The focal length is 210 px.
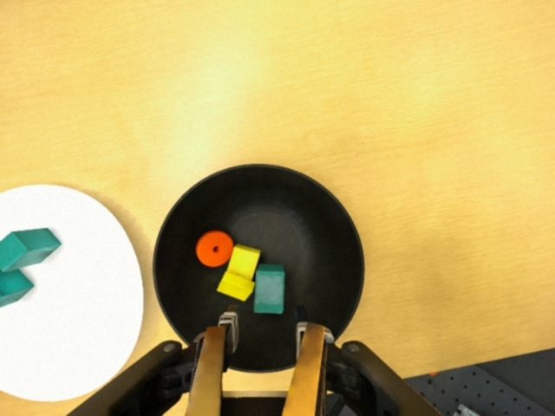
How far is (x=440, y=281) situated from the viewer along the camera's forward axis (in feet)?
0.772

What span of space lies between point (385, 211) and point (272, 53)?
216 mm

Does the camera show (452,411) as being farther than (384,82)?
Yes

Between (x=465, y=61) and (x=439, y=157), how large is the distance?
0.109 m

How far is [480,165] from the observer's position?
0.232 m

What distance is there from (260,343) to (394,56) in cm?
32.9

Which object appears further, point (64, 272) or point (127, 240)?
point (64, 272)

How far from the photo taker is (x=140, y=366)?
3.67 inches

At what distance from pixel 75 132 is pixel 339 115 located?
0.293 m

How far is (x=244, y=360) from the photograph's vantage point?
0.581ft

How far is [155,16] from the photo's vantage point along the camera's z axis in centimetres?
22.7

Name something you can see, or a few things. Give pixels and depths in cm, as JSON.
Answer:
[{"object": "orange disc", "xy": [225, 253], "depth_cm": 21.7}, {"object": "green block", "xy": [274, 284], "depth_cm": 19.0}, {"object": "yellow block", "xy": [245, 258], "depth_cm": 21.4}]

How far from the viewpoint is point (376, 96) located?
229 mm

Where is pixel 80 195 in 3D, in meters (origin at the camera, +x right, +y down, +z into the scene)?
(-0.207, -0.013, 0.218)

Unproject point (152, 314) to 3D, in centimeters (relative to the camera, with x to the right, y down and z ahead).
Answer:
(-14.3, 12.1, 23.6)

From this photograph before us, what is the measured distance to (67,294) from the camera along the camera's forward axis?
0.768 feet

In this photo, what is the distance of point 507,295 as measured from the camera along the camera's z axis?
0.236 metres

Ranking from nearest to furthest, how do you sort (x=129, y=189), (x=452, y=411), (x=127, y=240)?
(x=127, y=240) < (x=129, y=189) < (x=452, y=411)
